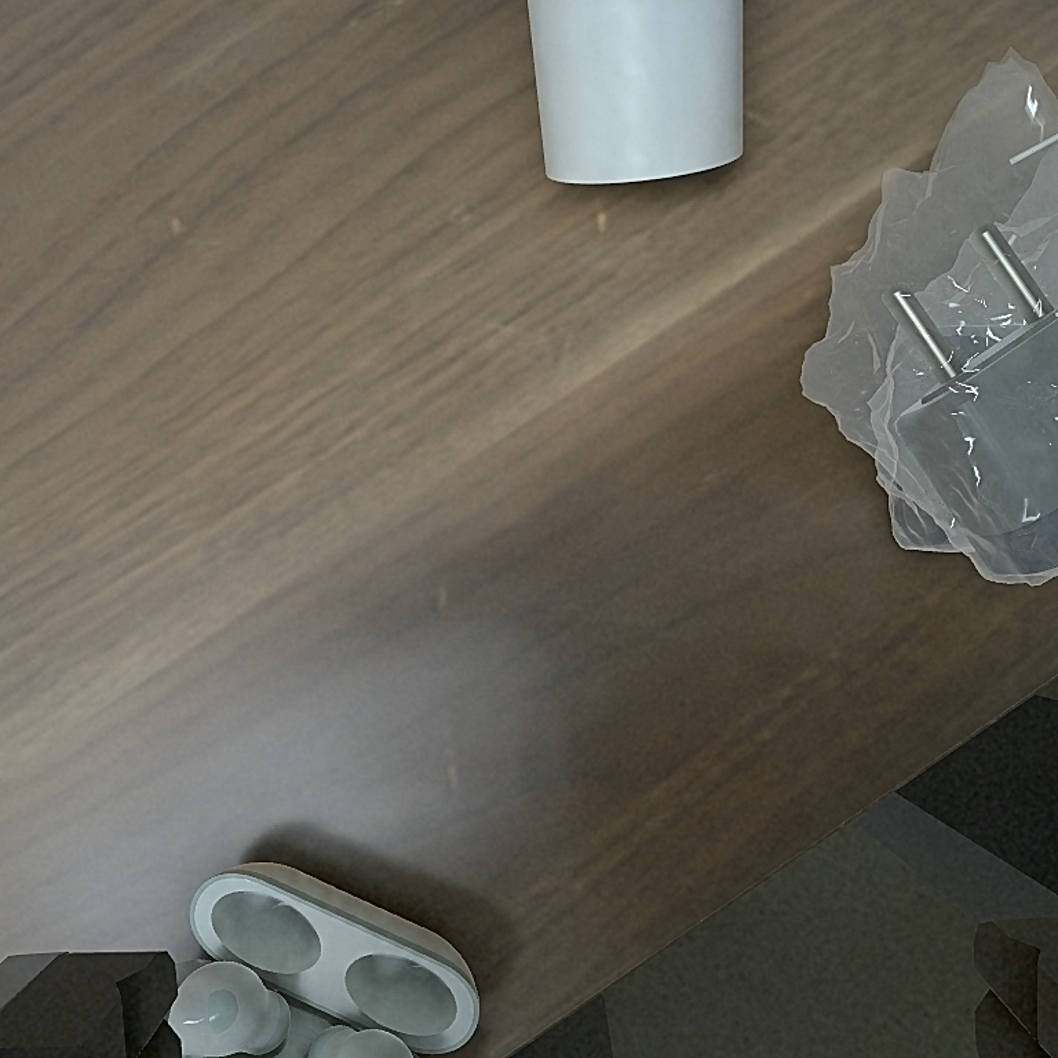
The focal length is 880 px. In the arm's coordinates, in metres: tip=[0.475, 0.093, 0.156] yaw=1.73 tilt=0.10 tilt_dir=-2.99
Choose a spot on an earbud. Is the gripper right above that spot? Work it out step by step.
Earbud: at (244, 1009)
Going straight down, the gripper lands at: (555, 769)
Gap right in the picture ≈ -0.058 m
Gap up in the picture ≈ -0.035 m
Picture right, in the arm's axes = (cos(yaw), sin(yaw)) = (cos(1.73), sin(1.73)) = (-0.159, 0.987)
Picture up, in the arm's axes = (-sin(yaw), cos(yaw)) = (-0.987, -0.159)
Move = gap right × picture right + gap up × picture up = -0.058 × (-0.159, 0.987) + (-0.035) × (-0.987, -0.159) = (0.044, -0.052) m
Target = tip + move = (0.475, 0.093) + (0.044, -0.052) = (0.519, 0.041) m
Distance to move = √(0.044² + (-0.052)²) = 0.068 m
Lined up (within 0.02 m)? 0.068 ≥ 0.02, so no
